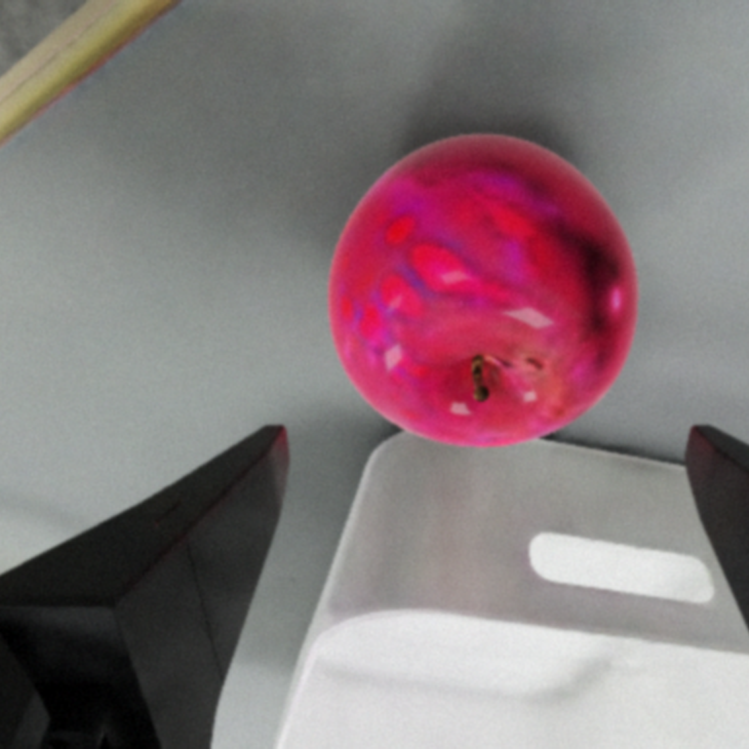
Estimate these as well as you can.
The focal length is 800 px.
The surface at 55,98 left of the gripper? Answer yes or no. yes
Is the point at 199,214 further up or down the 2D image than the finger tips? up
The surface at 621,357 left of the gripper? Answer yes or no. no
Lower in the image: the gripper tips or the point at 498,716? the point at 498,716
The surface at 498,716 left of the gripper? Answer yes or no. no
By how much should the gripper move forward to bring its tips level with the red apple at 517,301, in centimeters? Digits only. 2.1
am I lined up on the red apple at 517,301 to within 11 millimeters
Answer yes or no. no
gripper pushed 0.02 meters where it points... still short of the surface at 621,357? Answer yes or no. yes
